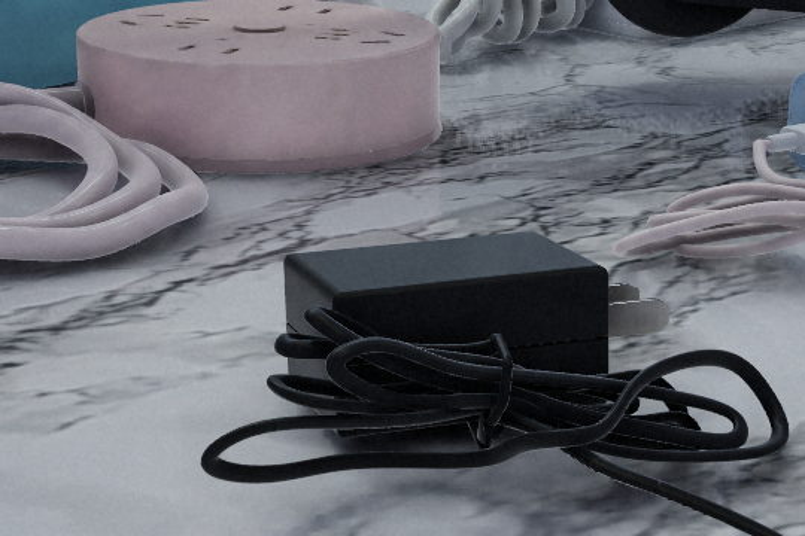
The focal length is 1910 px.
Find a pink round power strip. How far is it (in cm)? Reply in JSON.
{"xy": [172, 84], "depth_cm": 49.2}
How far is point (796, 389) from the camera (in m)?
0.35
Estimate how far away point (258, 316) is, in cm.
38.9
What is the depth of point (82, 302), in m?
0.40
